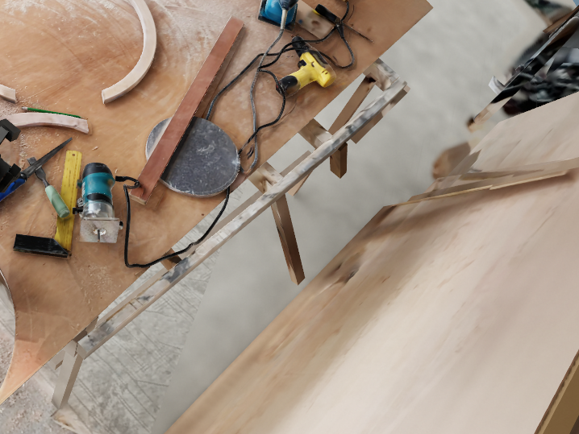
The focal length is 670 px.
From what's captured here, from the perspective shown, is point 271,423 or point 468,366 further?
point 271,423

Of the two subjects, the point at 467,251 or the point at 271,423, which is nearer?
the point at 271,423

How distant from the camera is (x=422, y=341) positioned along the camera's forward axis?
1.844 meters

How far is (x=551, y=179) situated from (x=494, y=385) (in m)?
1.029

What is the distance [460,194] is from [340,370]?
1022mm

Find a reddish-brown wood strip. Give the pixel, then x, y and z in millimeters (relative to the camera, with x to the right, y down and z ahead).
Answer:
(170, 133), at (-314, -222, 1769)

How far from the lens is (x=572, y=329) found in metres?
1.552

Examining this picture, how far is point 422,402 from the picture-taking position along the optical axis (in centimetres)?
160.0

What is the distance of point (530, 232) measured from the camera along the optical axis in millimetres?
2069

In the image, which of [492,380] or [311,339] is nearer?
[492,380]

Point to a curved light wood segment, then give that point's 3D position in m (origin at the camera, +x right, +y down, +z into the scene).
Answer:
(45,122), at (-0.611, -0.237, 1.658)

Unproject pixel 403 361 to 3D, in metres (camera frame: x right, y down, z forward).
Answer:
(0.300, 0.383, 1.799)

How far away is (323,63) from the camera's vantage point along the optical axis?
82.29 inches

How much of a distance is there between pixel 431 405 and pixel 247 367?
0.853m

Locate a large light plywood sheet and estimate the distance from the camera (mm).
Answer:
(436, 386), 1628 mm

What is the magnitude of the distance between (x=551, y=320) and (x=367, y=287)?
2.616 ft

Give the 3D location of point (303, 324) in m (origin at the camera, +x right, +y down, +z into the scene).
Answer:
(0.048, 0.376, 2.347)

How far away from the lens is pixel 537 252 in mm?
1940

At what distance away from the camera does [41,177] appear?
1583 mm

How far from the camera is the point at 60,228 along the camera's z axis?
5.058 feet
